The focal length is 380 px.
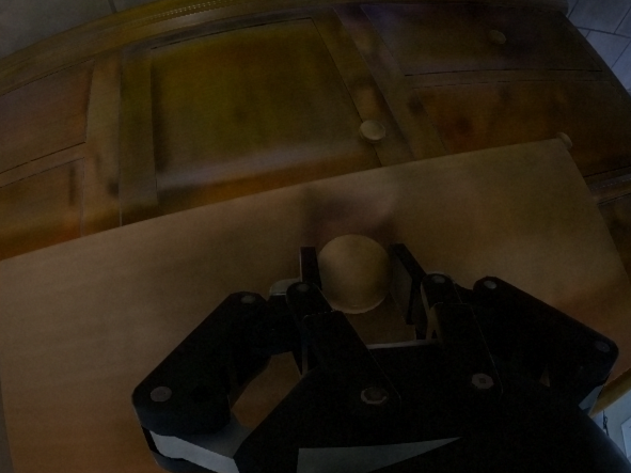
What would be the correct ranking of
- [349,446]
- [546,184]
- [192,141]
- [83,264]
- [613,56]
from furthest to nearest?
[613,56] > [192,141] > [546,184] > [83,264] > [349,446]

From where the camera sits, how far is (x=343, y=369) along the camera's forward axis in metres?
0.083

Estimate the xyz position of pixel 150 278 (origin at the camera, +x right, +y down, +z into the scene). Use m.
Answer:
(-0.085, 0.021, 0.183)

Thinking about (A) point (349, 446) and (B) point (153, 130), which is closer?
(A) point (349, 446)

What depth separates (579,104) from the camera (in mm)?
596

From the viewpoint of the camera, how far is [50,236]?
17.03 inches

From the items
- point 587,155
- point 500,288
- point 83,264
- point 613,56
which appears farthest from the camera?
point 613,56

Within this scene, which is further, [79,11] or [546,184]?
[79,11]

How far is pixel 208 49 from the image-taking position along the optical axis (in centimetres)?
58.4

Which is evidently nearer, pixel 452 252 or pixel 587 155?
pixel 452 252

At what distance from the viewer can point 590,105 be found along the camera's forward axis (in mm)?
600

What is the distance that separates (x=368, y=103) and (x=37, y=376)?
1.728 feet

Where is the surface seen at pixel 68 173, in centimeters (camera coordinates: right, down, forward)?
(-36.0, -9.5, 47.2)

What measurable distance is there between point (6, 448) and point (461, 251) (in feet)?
1.805

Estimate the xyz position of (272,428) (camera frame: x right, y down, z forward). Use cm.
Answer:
(-0.9, 4.1, 7.4)

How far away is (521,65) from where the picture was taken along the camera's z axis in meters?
0.619

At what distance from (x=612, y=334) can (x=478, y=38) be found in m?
0.654

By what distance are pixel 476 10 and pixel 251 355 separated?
0.865 metres

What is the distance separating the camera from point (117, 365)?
0.164m

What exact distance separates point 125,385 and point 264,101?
467mm

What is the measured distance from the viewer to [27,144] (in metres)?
0.491

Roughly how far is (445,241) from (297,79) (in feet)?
1.468

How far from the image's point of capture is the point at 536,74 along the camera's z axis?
0.615 m
